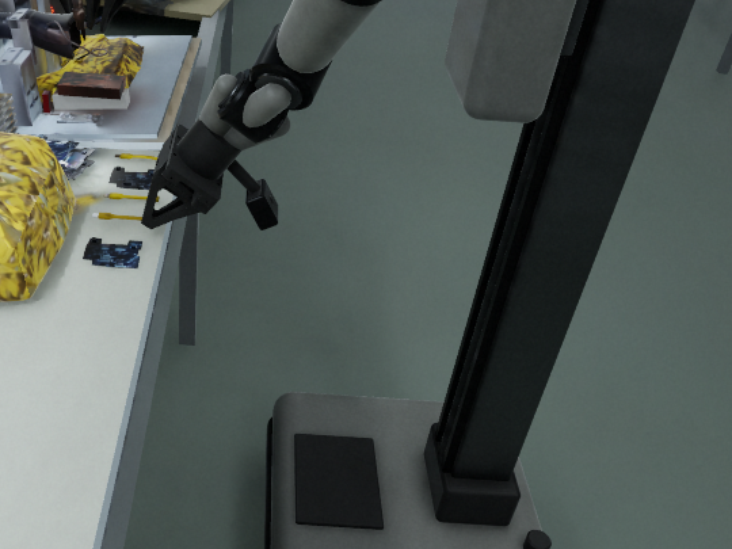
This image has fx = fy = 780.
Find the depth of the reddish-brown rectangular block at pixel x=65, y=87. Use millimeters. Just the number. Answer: 1035
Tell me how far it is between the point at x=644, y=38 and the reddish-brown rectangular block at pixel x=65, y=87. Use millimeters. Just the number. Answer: 727
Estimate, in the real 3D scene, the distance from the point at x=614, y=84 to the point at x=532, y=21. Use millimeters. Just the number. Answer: 150
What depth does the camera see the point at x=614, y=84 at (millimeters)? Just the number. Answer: 952
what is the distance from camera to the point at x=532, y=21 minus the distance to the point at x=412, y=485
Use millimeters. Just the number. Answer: -566
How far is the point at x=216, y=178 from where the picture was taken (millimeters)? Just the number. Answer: 820
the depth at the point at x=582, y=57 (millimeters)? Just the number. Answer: 938
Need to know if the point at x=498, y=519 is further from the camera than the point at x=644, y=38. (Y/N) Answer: Y
